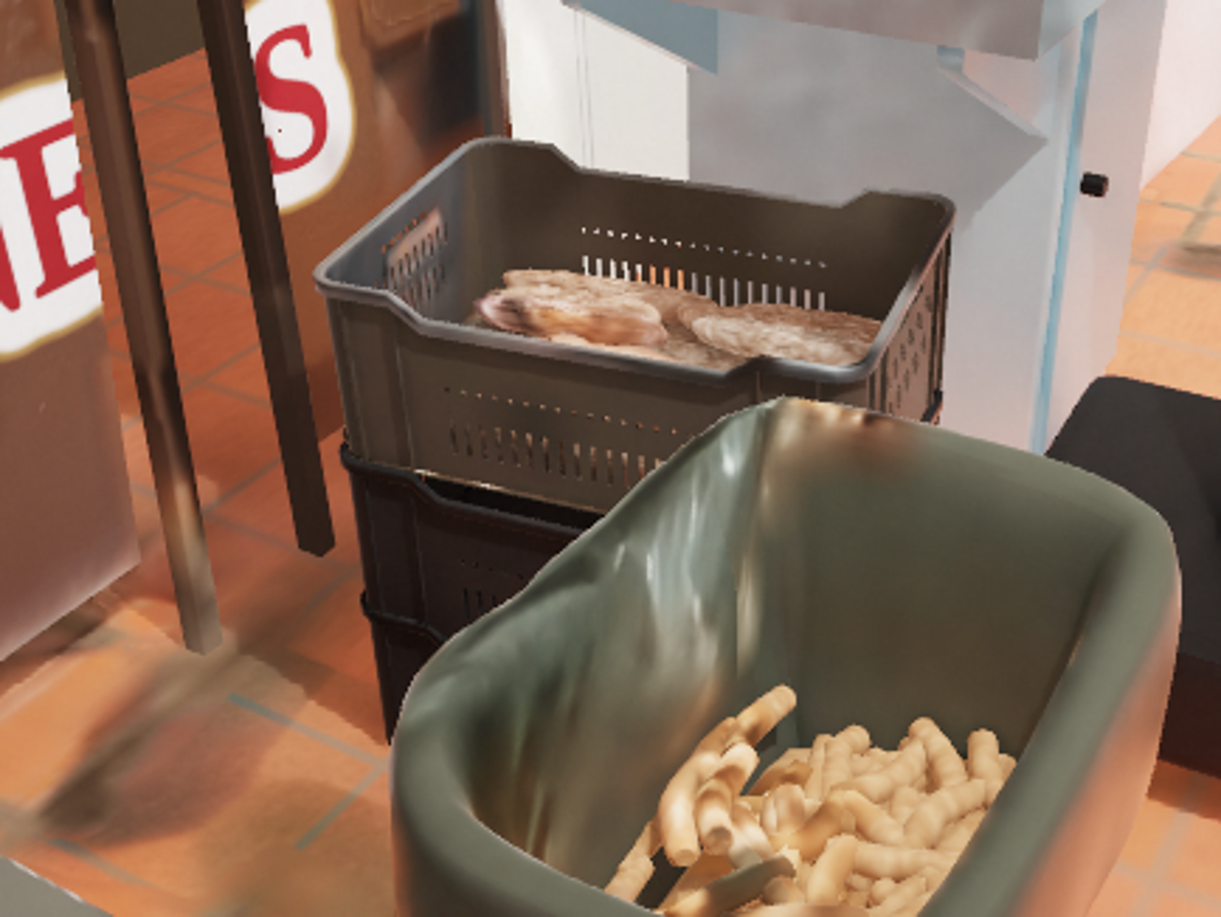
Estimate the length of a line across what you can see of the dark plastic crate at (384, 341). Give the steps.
True size ~ 66.9 cm
Edges: (324, 295), (941, 376)
Size in pixels = sqrt((941 - 324)**2 + (376 - 295)**2) = 622 px
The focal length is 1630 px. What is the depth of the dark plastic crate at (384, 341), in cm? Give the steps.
Distance from the camera = focal length * true size / size in pixels = 1630 * 66.9 / 622 = 175.3 cm
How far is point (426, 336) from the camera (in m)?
1.658
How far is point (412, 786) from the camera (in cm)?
101.0
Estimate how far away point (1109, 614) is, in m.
1.148
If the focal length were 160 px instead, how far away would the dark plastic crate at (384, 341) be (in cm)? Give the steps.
Distance from the camera = focal length * true size / size in pixels = 160 * 66.9 / 622 = 17.2 cm
